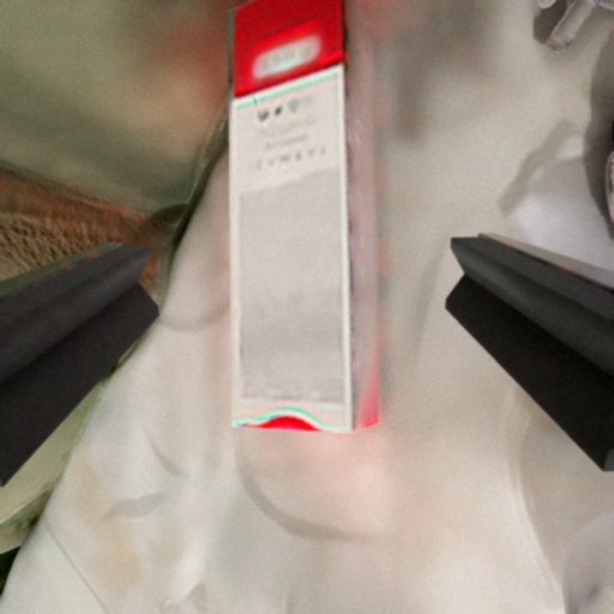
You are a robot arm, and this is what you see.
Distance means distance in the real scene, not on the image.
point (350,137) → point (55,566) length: 35.3 cm.
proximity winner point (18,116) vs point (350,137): Point (350,137).
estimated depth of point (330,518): 22.1 cm.
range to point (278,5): 19.6 cm.
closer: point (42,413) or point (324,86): Point (42,413).
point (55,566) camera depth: 31.1 cm.
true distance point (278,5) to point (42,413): 20.2 cm.
